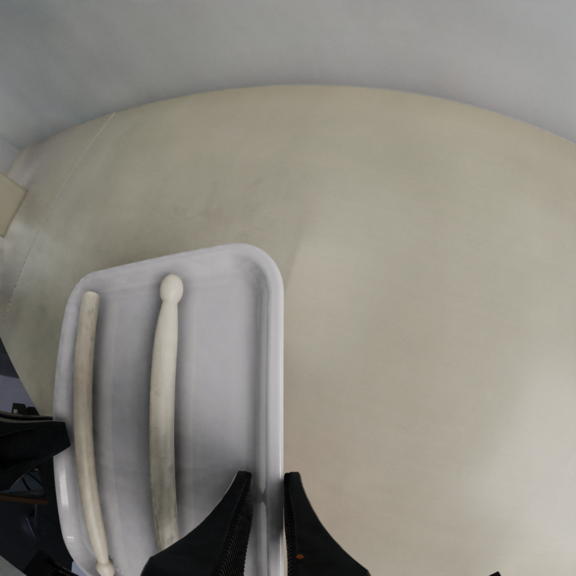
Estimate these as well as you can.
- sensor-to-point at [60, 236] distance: 46.9 cm
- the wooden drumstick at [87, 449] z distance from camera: 13.9 cm
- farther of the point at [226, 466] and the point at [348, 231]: the point at [348, 231]
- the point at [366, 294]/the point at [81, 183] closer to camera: the point at [366, 294]
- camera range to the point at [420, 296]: 24.3 cm
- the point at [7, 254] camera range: 59.1 cm
